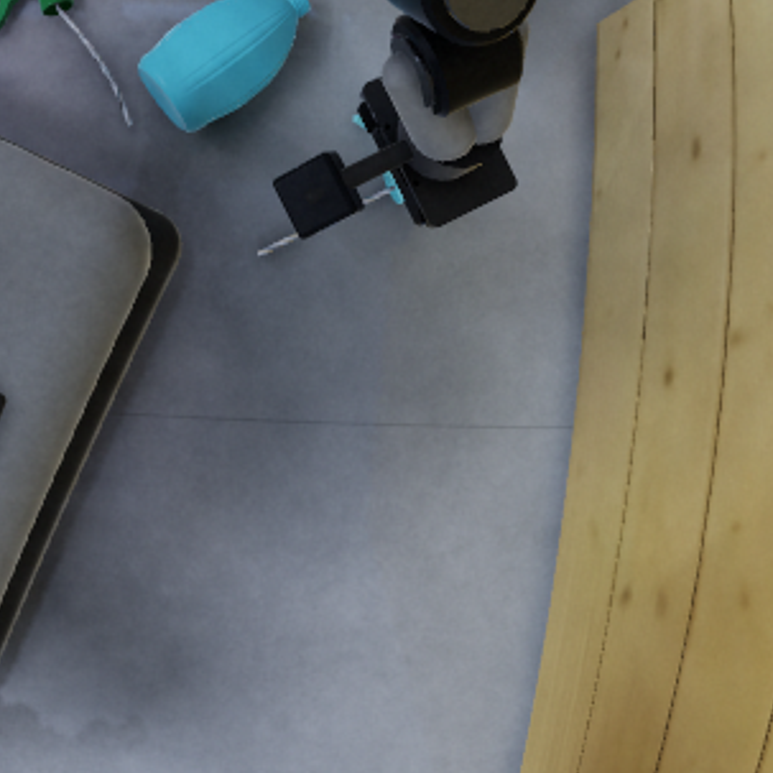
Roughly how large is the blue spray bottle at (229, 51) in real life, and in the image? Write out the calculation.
True size ≈ 14.6 cm
Endpoints: (156, 100), (307, 0)
Apparent size = √((307 - 156)² + (100 - 0)²) = 181 px
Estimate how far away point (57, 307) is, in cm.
47.6
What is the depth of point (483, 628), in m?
0.700
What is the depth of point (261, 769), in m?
0.681
